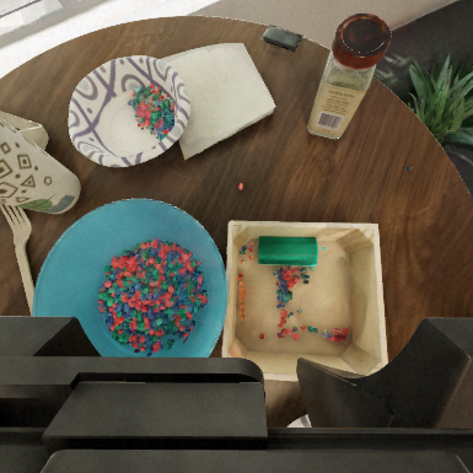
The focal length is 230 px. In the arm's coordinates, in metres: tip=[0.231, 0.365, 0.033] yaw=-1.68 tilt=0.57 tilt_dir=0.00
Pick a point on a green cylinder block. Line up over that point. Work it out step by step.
Green cylinder block: at (296, 250)
Going straight down, the gripper lands at: (250, 331)
Offset right in the picture ≈ 0.047 m
Offset up in the picture ≈ 0.083 m
Picture right, in the arm's axes = (cos(yaw), sin(yaw)) = (cos(-1.68), sin(-1.68)) = (-0.109, -0.994)
Picture up, in the arm's axes = (-sin(yaw), cos(yaw)) = (0.994, -0.109)
Move = offset right × picture right + offset up × picture up = 0.047 × (-0.109, -0.994) + 0.083 × (0.994, -0.109) = (0.077, -0.056) m
Target = tip + move = (0.231, 0.365) + (0.077, -0.056) = (0.308, 0.309) m
Distance to move = √(0.077² + (-0.056)²) = 0.095 m
Lined up already (within 0.02 m)? 0.095 ≥ 0.02, so no
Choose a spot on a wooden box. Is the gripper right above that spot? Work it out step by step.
Wooden box: at (333, 281)
Going straight down, the gripper lands at: (250, 331)
Offset right in the picture ≈ 0.090 m
Offset up in the picture ≈ 0.052 m
Picture right, in the arm's axes = (cos(yaw), sin(yaw)) = (cos(-1.68), sin(-1.68)) = (-0.109, -0.994)
Picture up, in the arm's axes = (-sin(yaw), cos(yaw)) = (0.994, -0.109)
Move = offset right × picture right + offset up × picture up = 0.090 × (-0.109, -0.994) + 0.052 × (0.994, -0.109) = (0.042, -0.095) m
Target = tip + move = (0.231, 0.365) + (0.042, -0.095) = (0.273, 0.270) m
Distance to move = √(0.042² + (-0.095)²) = 0.104 m
Lined up (within 0.02 m)? 0.104 ≥ 0.02, so no
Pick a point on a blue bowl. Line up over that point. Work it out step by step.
Blue bowl: at (69, 294)
Going straight down, the gripper lands at: (250, 331)
Offset right in the picture ≈ -0.178 m
Offset up in the picture ≈ 0.040 m
Picture right, in the arm's axes = (cos(yaw), sin(yaw)) = (cos(-1.68), sin(-1.68)) = (-0.109, -0.994)
Picture up, in the arm's axes = (-sin(yaw), cos(yaw)) = (0.994, -0.109)
Move = offset right × picture right + offset up × picture up = -0.178 × (-0.109, -0.994) + 0.040 × (0.994, -0.109) = (0.059, 0.173) m
Target = tip + move = (0.231, 0.365) + (0.059, 0.173) = (0.290, 0.538) m
Distance to move = √(0.059² + 0.173²) = 0.183 m
Lined up already (within 0.02 m)? 0.183 ≥ 0.02, so no
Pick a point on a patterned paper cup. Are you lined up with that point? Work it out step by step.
Patterned paper cup: at (0, 160)
Going straight down, the gripper lands at: (250, 331)
Offset right in the picture ≈ -0.209 m
Offset up in the picture ≈ 0.153 m
Picture right, in the arm's axes = (cos(yaw), sin(yaw)) = (cos(-1.68), sin(-1.68)) = (-0.109, -0.994)
Picture up, in the arm's axes = (-sin(yaw), cos(yaw)) = (0.994, -0.109)
Move = offset right × picture right + offset up × picture up = -0.209 × (-0.109, -0.994) + 0.153 × (0.994, -0.109) = (0.175, 0.191) m
Target = tip + move = (0.231, 0.365) + (0.175, 0.191) = (0.406, 0.556) m
Distance to move = √(0.175² + 0.191²) = 0.259 m
Lined up (within 0.02 m)? 0.259 ≥ 0.02, so no
